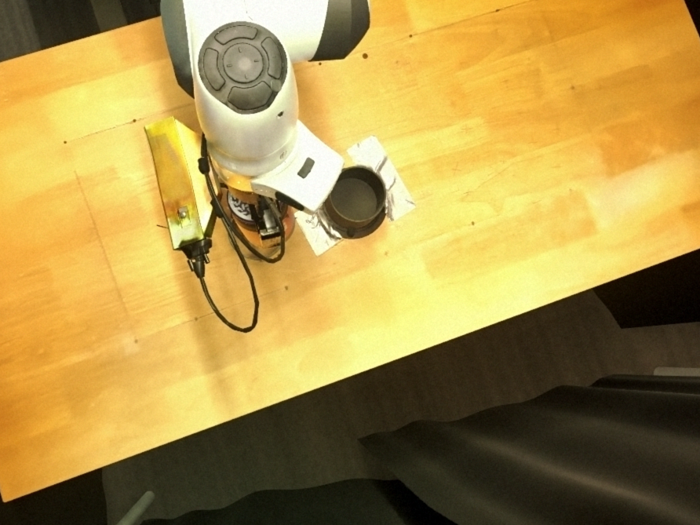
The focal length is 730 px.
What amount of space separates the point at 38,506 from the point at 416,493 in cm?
61.9

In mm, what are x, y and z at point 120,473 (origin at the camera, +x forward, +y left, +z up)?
(1806, 570, -524)

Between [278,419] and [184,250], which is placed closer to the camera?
[184,250]

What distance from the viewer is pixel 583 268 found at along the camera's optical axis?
1098mm

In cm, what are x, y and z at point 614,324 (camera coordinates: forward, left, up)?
(198.8, -71.3, -16.7)

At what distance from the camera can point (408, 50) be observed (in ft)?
3.66

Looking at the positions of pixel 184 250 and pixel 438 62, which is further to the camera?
pixel 438 62

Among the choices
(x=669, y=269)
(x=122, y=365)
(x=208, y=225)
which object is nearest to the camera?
(x=208, y=225)

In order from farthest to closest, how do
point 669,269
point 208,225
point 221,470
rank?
point 221,470 → point 669,269 → point 208,225

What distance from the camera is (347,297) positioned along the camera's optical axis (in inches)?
41.57

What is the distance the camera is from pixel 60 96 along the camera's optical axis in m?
1.05

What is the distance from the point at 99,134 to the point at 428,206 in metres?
0.49

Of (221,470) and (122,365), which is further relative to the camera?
(221,470)

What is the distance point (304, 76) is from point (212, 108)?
55.0 cm

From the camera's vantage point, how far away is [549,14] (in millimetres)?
1148

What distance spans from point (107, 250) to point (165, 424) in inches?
10.17

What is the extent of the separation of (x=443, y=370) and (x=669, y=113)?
0.96m

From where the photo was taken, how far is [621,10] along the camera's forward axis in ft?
3.81

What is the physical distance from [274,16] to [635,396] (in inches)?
46.03

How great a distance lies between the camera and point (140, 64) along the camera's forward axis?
3.512 feet

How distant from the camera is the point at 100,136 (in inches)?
41.35

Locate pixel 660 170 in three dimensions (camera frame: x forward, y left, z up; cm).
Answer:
(113.2, -47.5, 14.1)

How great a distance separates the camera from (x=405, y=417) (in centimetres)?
189.7
